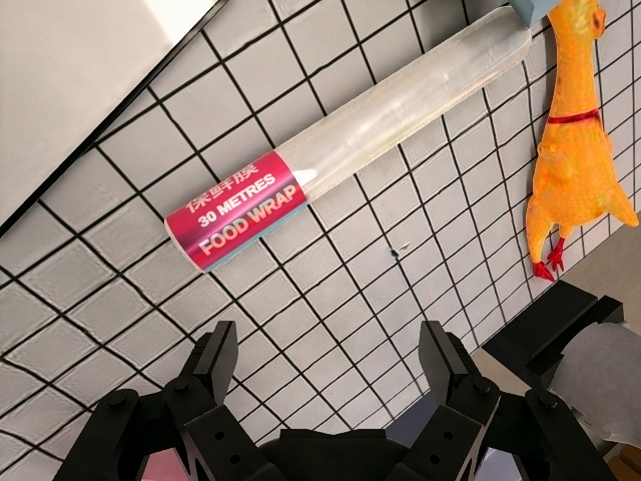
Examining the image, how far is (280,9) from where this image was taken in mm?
234

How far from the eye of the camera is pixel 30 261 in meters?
0.23

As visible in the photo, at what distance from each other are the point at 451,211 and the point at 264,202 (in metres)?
0.21

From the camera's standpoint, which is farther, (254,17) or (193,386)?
(254,17)

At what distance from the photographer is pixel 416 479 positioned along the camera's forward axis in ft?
0.27

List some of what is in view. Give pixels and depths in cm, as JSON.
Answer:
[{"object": "plastic wrap roll", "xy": [381, 111], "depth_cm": 24.2}, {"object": "orange rubber chicken", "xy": [565, 191], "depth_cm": 35.0}]

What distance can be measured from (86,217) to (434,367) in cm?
23.1

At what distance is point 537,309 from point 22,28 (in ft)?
2.23

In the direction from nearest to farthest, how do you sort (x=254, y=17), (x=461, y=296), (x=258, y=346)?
(x=254, y=17) → (x=258, y=346) → (x=461, y=296)

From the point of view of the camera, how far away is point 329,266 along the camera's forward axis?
0.32m

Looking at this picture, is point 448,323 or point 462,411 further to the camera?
point 448,323

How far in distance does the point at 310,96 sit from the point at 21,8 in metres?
0.17

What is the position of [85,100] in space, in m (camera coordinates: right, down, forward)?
(-0.139, -0.083, 0.208)

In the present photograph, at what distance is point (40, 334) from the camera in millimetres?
248

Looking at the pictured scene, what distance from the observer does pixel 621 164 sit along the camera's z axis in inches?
17.22

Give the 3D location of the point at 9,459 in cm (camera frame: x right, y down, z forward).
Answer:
(-24.2, 17.0, 27.3)

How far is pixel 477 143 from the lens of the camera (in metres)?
0.34

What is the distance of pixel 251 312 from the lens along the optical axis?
0.31m
